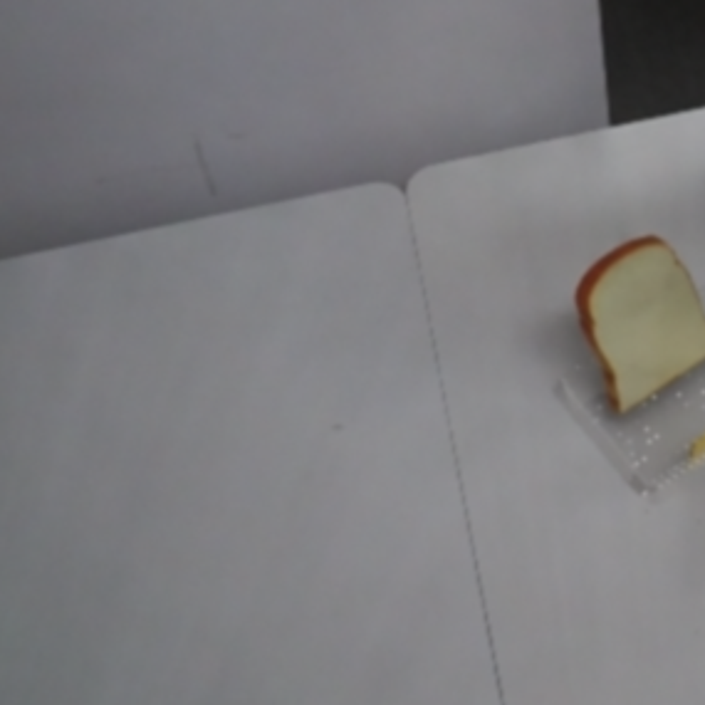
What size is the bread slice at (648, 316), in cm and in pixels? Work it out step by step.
Real size ≈ 10.6 cm
Edge pixels: (589, 342), (697, 296)
Size in the image = √((697 - 589)² + (342 - 296)²) = 117 px
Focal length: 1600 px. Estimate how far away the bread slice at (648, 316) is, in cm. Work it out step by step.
Depth = focal length · real size / size in the image = 1600 · 10.6 / 117 = 145.0 cm
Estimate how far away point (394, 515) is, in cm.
134.4
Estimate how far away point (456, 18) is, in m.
1.460
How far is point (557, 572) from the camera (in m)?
1.297
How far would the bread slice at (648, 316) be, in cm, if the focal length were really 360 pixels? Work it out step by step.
Depth = focal length · real size / size in the image = 360 · 10.6 / 117 = 32.6 cm
